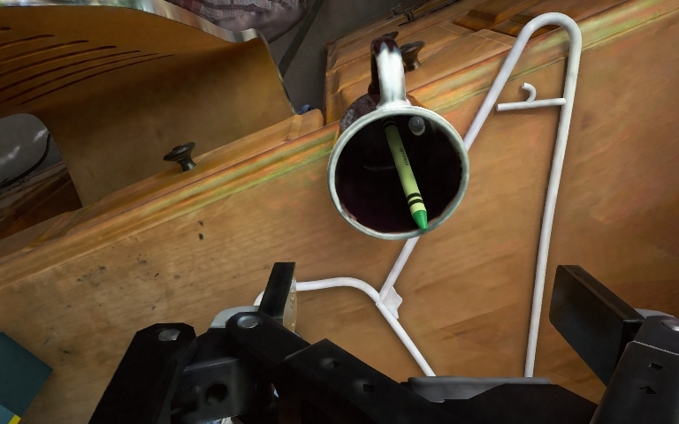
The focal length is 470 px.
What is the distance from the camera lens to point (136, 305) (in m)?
0.383

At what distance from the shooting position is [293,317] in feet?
0.474

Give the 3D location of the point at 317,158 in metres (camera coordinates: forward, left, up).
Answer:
(0.331, 0.015, 0.038)

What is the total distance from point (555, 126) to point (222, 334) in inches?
11.30

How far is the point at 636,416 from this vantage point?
7.7 cm

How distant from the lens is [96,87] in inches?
23.24

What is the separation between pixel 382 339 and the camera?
402mm

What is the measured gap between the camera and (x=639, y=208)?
13.83 inches

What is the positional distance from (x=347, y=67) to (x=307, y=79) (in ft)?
1.473

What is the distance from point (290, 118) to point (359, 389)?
1.244ft

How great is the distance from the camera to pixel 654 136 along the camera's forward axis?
0.327 m

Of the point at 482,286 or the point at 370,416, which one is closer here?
the point at 370,416

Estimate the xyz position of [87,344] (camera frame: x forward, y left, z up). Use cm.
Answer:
(40.0, 21.4, -11.3)

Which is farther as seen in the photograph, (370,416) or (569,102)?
(569,102)

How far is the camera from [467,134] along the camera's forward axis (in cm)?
31.9

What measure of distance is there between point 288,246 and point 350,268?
0.052 metres

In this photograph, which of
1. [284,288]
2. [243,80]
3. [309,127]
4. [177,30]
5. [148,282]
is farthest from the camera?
[243,80]
